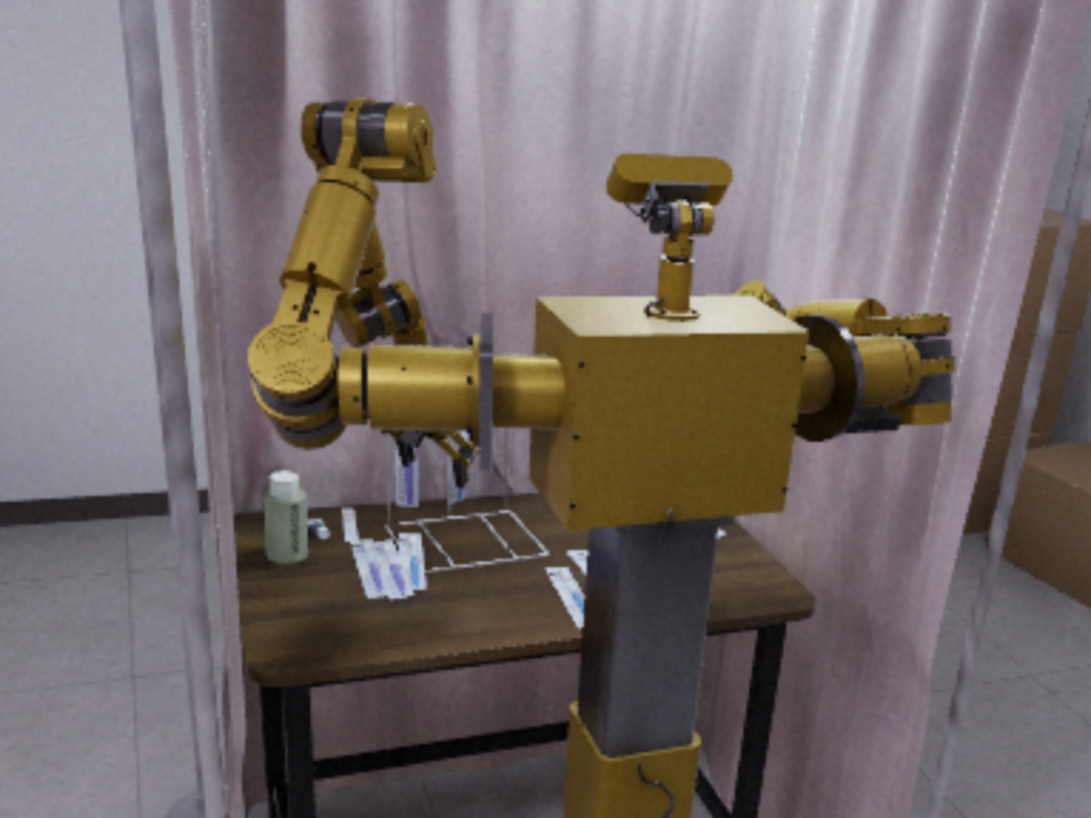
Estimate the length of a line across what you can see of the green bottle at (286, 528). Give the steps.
Real size ≈ 12.2 cm
Endpoints: (286, 498), (286, 564)
Size in the image = 564 - 498 = 66 px
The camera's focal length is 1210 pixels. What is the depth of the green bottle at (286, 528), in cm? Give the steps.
Depth = focal length * real size / size in the image = 1210 * 12.2 / 66 = 223.7 cm
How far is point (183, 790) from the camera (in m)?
2.702
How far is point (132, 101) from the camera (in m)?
1.990
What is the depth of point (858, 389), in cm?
161.8
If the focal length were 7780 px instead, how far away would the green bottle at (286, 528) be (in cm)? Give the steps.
Depth = focal length * real size / size in the image = 7780 * 12.2 / 66 = 1438.1 cm
